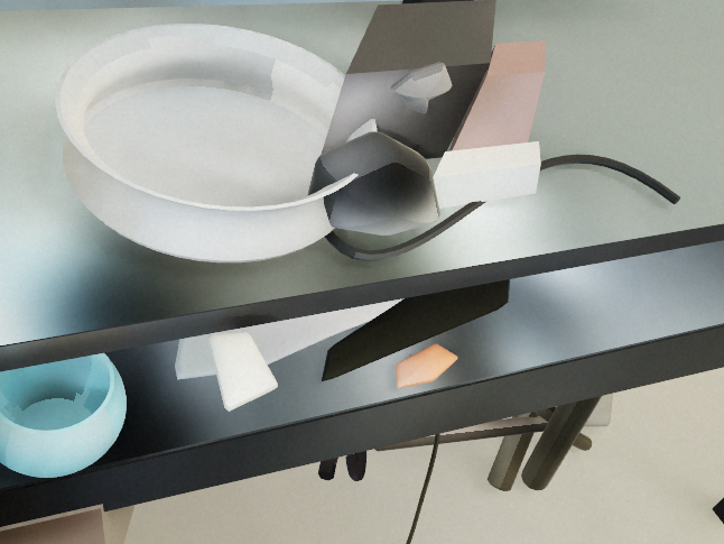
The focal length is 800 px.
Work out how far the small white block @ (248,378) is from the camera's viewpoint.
about 43.0cm
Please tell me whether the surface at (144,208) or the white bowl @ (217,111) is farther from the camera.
the white bowl @ (217,111)
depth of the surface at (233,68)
about 60.7cm
